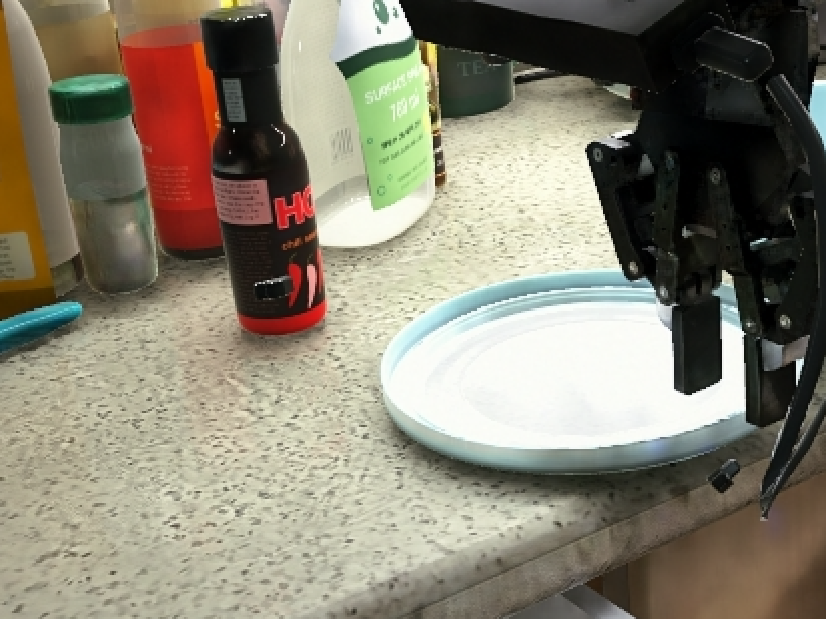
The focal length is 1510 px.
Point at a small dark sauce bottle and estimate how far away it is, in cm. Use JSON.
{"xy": [261, 167], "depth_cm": 71.6}
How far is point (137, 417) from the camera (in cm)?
67.5
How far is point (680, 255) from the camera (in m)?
0.586
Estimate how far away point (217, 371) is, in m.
0.717
